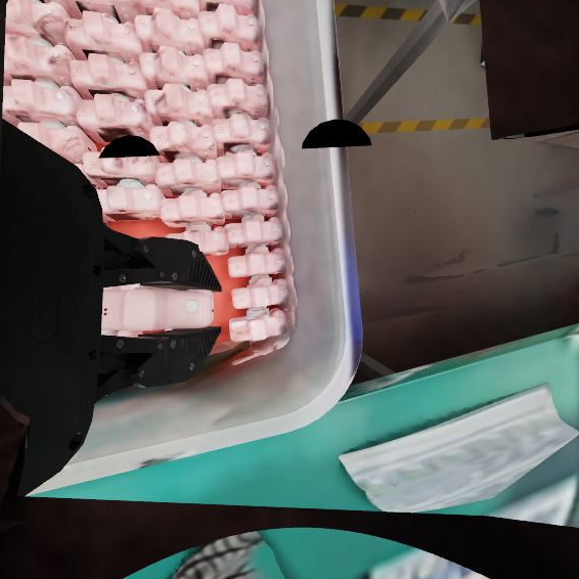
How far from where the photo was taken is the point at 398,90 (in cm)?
112.1

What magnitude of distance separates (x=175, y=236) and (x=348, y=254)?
0.717ft

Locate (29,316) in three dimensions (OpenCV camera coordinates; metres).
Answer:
(-0.058, 0.006, 0.054)

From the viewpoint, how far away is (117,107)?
292mm

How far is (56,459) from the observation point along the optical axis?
6.0 centimetres

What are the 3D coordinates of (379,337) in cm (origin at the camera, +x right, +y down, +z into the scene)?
(42.6, 22.6, 119.0)

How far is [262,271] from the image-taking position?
1.097ft

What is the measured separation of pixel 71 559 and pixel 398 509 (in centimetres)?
45.4

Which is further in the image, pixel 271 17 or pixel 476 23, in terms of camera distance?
pixel 476 23

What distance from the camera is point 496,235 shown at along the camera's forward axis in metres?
1.32

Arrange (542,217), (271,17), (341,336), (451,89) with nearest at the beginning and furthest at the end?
1. (341,336)
2. (271,17)
3. (451,89)
4. (542,217)

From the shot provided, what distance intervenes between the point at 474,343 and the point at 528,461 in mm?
1128

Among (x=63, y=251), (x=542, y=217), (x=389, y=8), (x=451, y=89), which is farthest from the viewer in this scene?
(x=542, y=217)

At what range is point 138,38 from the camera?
1.006 feet

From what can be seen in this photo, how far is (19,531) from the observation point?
0.01m

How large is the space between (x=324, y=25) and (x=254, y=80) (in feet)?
0.50

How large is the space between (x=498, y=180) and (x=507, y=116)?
174.7cm

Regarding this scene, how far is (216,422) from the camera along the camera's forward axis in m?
0.23

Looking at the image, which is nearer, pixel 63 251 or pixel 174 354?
pixel 63 251

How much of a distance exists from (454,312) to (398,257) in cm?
44.1

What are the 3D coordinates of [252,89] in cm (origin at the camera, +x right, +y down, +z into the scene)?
(-5.0, -27.1, 33.6)

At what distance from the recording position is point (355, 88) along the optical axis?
3.512 ft

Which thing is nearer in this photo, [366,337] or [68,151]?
[68,151]
